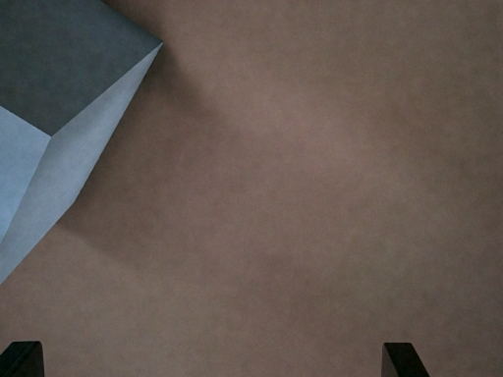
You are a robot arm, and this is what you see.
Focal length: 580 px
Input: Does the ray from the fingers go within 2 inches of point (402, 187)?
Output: No
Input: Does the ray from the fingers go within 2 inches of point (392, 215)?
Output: No
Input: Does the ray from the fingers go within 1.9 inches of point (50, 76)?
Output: No
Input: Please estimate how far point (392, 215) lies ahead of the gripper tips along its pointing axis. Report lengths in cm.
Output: Looks like 9.4 centimeters.
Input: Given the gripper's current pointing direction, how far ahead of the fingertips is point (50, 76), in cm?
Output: Roughly 2.2 centimeters.
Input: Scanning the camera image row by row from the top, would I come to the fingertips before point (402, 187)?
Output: No.
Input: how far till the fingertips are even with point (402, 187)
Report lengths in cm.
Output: 8.9 centimeters or so.
